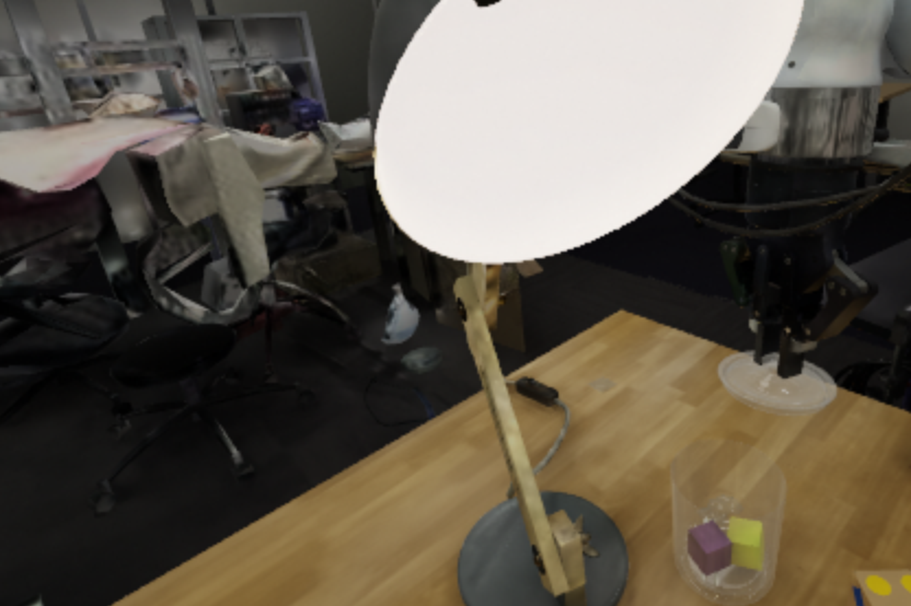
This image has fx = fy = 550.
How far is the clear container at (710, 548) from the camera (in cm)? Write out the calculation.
Actual size ≈ 8.1 cm
Edges: (672, 522), (781, 522)
Size in pixels = 781 - 672 = 109 px
Depth = focal length × actual size / size in pixels = 550 × 8.1 / 109 = 40.9 cm
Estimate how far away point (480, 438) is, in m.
0.652
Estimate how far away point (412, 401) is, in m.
1.984
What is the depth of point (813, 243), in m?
0.406
